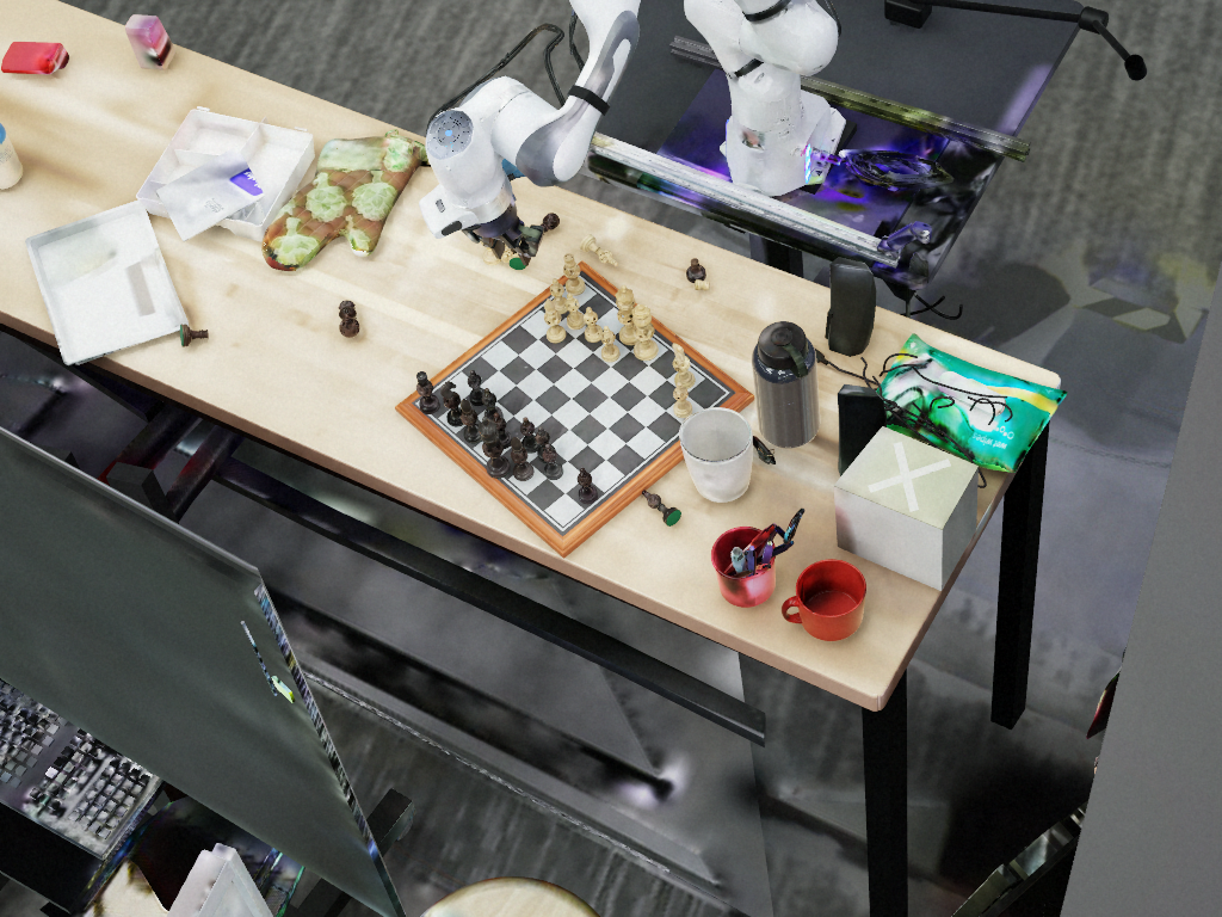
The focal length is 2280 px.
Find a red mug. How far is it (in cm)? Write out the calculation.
Pixel: (834, 594)
Endpoints: (810, 633), (850, 564)
Size in pixels = sqrt((850 - 810)^2 + (633 - 564)^2) = 80 px
Physical size ≈ 10.9 cm
Distance from the camera = focal length * physical size / size in pixels = 2280 * 10.9 / 80 = 310.6 cm
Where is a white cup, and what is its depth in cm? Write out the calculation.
Pixel: (717, 478)
Endpoints: (709, 408), (732, 500)
Size in pixels = sqrt((732 - 709)^2 + (500 - 408)^2) = 95 px
Physical size ≈ 13.7 cm
Distance from the camera = focal length * physical size / size in pixels = 2280 * 13.7 / 95 = 328.8 cm
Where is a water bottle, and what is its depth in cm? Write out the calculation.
Pixel: (795, 416)
Endpoints: (755, 397), (818, 391)
Size in pixels = sqrt((818 - 755)^2 + (397 - 391)^2) = 63 px
Physical size ≈ 8.9 cm
Distance from the camera = focal length * physical size / size in pixels = 2280 * 8.9 / 63 = 322.1 cm
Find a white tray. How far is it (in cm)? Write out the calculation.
Pixel: (96, 296)
Endpoints: (45, 303), (164, 263)
Size in pixels = sqrt((164 - 45)^2 + (303 - 263)^2) = 126 px
Physical size ≈ 19.5 cm
Distance from the camera = focal length * physical size / size in pixels = 2280 * 19.5 / 126 = 352.9 cm
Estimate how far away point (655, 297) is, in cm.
346.1
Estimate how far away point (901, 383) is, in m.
3.276
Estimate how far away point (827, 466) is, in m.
3.252
